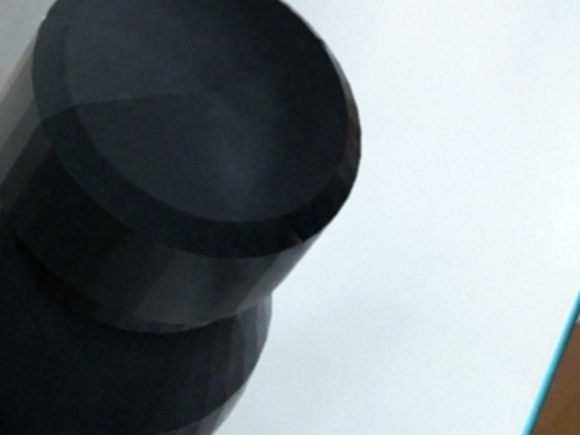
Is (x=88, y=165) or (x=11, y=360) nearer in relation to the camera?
(x=88, y=165)

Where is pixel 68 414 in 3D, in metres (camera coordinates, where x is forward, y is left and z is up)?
(0.494, 0.035, -0.031)

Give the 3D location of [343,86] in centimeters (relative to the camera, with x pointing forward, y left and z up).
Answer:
(48.2, -0.8, 2.0)

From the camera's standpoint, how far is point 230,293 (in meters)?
0.474

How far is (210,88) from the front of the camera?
472 mm

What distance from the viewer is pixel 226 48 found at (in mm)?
477

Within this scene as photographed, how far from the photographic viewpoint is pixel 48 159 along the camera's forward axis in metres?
0.462

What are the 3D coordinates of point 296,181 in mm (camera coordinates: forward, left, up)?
(469, -1, 5)

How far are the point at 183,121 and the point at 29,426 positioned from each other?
0.200 feet

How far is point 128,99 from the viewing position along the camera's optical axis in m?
0.465

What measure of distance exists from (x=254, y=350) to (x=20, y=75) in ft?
0.226

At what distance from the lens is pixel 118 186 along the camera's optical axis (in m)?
0.458

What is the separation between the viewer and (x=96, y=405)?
1.620 ft

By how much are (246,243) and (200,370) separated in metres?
0.042

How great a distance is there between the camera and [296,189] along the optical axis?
46.9cm

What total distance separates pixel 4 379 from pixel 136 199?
0.163ft

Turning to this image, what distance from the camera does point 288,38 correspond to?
0.482 meters

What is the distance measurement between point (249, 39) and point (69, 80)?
0.032 metres

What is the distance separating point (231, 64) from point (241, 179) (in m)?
0.020
